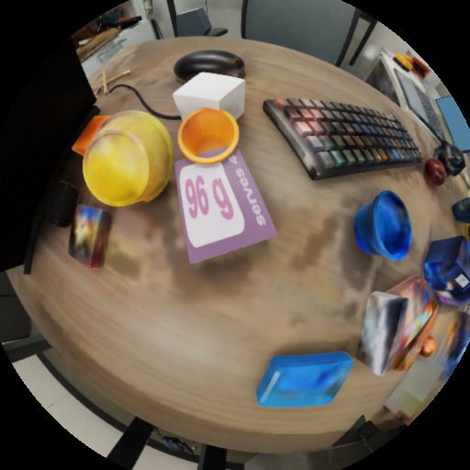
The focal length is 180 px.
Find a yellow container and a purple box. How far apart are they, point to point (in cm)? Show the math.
Yellow container: at (136, 175), depth ≈ 12.1 cm
Purple box: at (222, 220), depth ≈ 13.8 cm
Gap in the image plane ≈ 7.8 cm
Depth gap = 13.8 − 12.1 = 1.7 cm
Total distance = √(gap in the image plane² + depth gap²) = √(7.8² + 1.7²) = 8.0 cm
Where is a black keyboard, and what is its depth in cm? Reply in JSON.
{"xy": [332, 129], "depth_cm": 16.1}
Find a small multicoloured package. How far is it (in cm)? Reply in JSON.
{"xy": [96, 226], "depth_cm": 15.6}
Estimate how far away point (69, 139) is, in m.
0.18
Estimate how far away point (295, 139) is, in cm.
16.7
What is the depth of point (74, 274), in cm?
16.9
